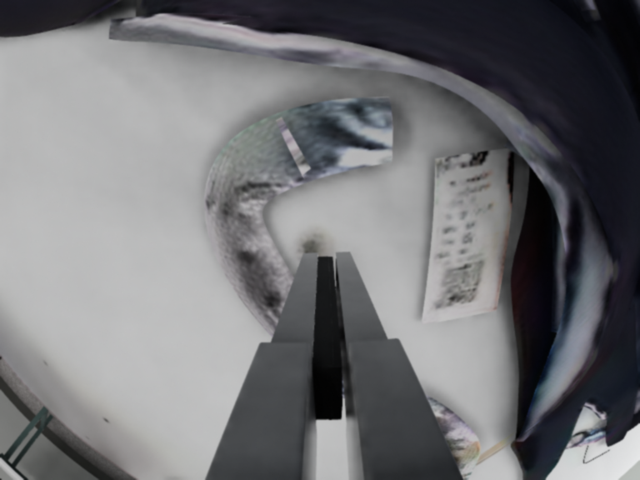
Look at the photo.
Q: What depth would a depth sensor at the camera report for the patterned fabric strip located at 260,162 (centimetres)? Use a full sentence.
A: The patterned fabric strip located at 260,162 is at a depth of 9.1cm.
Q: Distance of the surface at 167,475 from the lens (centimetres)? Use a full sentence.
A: Looking through the camera, the surface at 167,475 is about 17.5cm away.
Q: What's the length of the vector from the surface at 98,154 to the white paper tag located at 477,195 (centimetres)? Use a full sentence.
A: The distance from the surface at 98,154 to the white paper tag located at 477,195 is 15.7cm.
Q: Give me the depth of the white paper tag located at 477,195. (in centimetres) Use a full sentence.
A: Seen from the camera, the white paper tag located at 477,195 lies at a depth of 9.8cm.
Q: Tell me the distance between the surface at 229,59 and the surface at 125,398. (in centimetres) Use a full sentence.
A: The Euclidean distance from the surface at 229,59 to the surface at 125,398 measures 20.3cm.
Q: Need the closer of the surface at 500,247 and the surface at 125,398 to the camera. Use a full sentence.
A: Comparing the surface at 500,247 and the surface at 125,398, the smaller distance from the camera belongs to the surface at 500,247.
